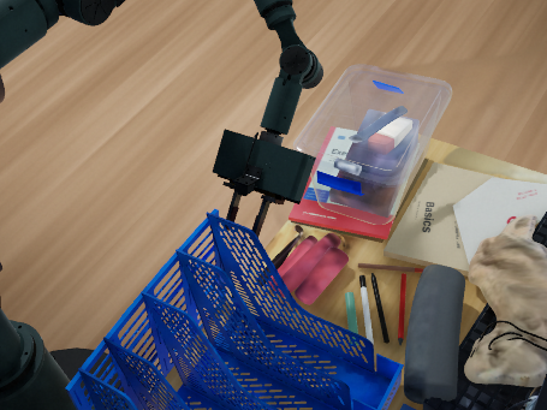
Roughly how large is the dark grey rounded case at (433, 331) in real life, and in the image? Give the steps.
True size ~ 21.8 cm
Edge pixels: (428, 399), (439, 264)
Apparent size = sqrt((439 - 428)**2 + (399 - 264)**2) = 135 px
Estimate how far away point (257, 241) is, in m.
0.975
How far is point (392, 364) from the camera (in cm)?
103.4
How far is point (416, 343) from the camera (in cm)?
102.7
